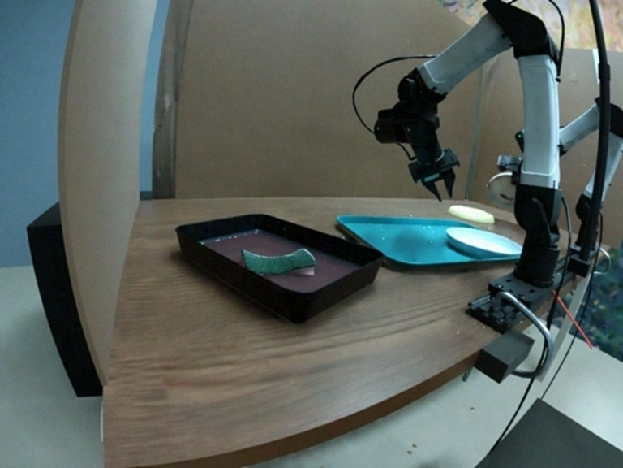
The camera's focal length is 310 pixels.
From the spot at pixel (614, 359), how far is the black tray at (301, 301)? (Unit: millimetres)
~2261 millimetres
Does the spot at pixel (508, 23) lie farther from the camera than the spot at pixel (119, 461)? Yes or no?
yes
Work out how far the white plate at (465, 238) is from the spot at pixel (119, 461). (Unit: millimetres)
~745 millimetres
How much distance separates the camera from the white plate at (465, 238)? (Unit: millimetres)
~673 millimetres
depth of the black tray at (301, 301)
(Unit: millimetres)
~284 millimetres
